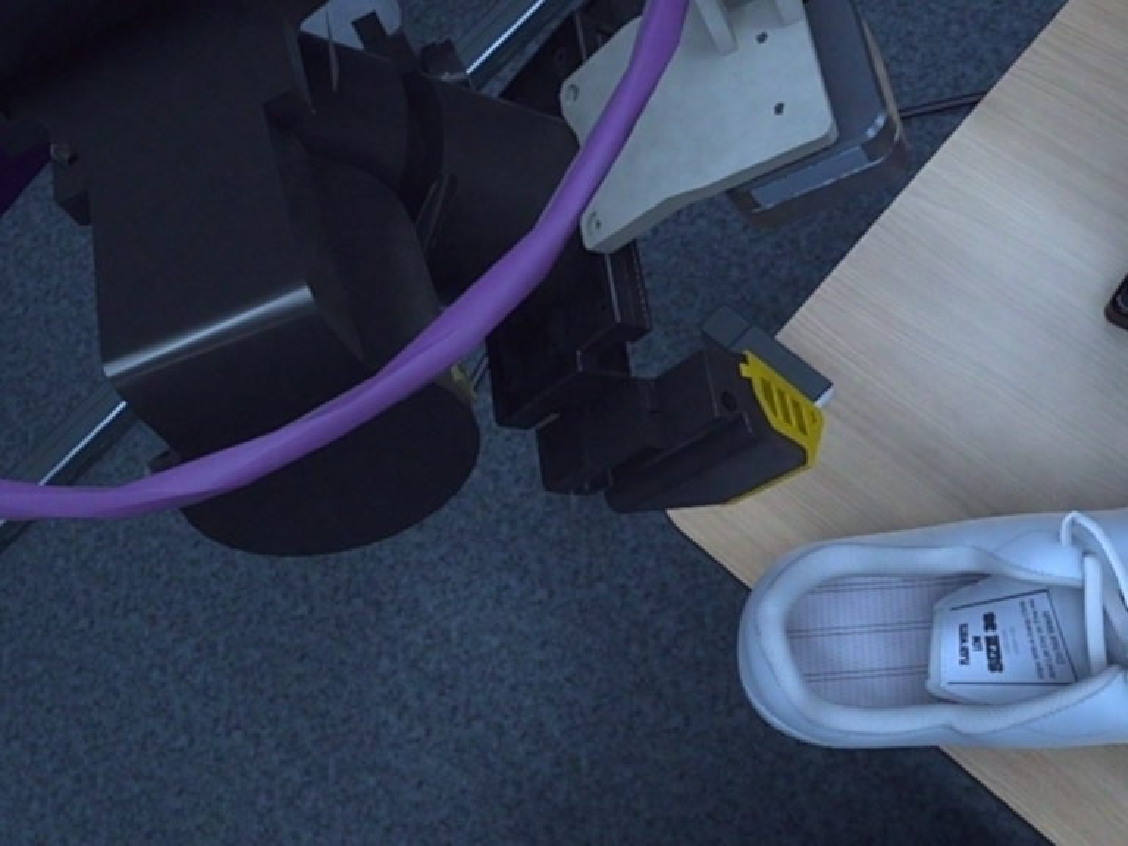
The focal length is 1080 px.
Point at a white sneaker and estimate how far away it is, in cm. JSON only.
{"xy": [892, 664], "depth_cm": 45.2}
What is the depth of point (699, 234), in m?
1.206
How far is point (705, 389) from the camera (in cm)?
27.6
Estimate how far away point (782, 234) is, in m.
1.186
